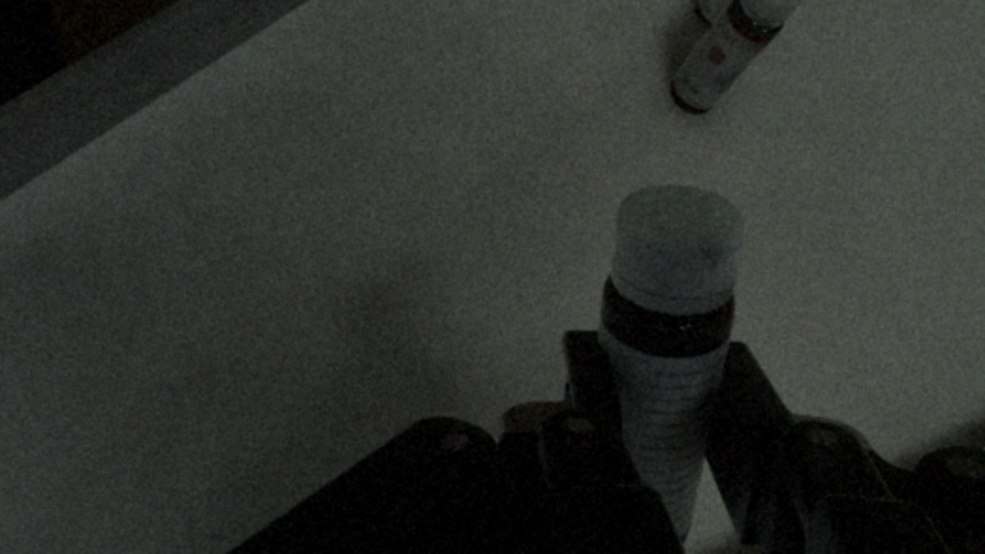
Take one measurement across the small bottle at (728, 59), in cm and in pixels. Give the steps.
True size: about 2.3 cm
Endpoints: (702, 39), (744, 71)
Size in the image = sqrt((744 - 702)^2 + (71 - 39)^2) = 53 px
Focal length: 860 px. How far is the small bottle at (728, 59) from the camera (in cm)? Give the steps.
Depth = focal length * true size / size in the image = 860 * 2.3 / 53 = 37.3 cm
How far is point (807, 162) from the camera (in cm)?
41.3
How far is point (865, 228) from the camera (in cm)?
40.6
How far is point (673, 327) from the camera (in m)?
0.145
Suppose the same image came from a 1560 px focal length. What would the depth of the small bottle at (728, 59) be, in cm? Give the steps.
Depth = focal length * true size / size in the image = 1560 * 2.3 / 53 = 67.7 cm
